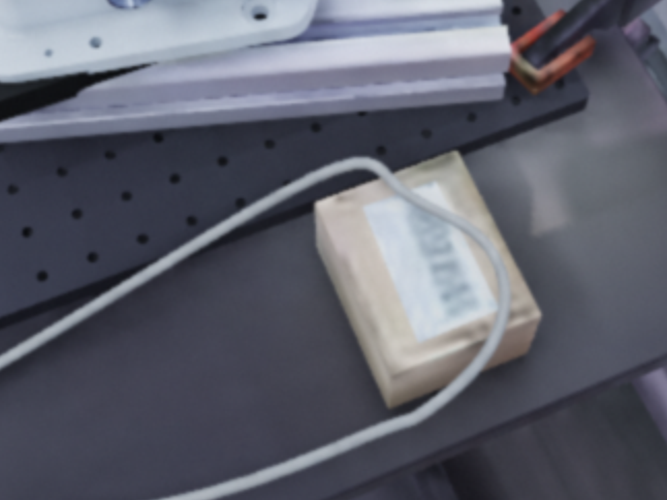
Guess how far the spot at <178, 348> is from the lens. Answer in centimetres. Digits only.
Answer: 60.0
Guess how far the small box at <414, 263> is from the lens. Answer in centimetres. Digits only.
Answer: 56.0
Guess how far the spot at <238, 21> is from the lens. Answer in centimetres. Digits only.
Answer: 58.3
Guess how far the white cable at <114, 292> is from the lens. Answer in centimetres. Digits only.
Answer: 58.3
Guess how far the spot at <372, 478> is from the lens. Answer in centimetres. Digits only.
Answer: 57.3
